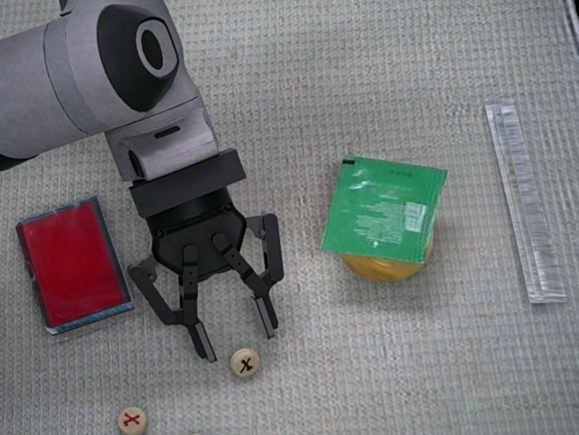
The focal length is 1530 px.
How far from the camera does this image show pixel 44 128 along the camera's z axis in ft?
3.867

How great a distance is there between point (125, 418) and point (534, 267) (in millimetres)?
384

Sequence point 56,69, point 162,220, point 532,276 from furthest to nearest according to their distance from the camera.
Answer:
point 532,276
point 162,220
point 56,69

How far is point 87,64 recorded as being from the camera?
1.149 metres

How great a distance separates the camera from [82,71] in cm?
115.1

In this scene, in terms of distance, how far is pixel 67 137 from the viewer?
1.191m

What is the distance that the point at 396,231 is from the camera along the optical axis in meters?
1.335

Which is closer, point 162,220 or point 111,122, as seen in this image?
point 111,122

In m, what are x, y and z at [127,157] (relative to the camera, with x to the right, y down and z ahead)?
(-0.133, -0.049, 1.252)

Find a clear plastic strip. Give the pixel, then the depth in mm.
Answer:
(542,255), 1372 mm

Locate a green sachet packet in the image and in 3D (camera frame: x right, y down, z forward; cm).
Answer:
[371, 194], at (7.2, -2.0, 135.4)

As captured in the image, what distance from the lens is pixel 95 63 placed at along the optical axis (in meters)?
1.148

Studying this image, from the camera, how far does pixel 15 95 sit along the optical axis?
1168 millimetres

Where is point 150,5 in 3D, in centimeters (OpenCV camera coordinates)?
(-11.3, -17.2, 124.7)

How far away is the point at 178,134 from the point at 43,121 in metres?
0.113

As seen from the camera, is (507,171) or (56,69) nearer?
(56,69)

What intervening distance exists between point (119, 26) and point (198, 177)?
0.142 metres

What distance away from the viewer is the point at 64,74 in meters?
1.155

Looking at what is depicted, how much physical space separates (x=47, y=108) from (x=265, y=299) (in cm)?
27.2
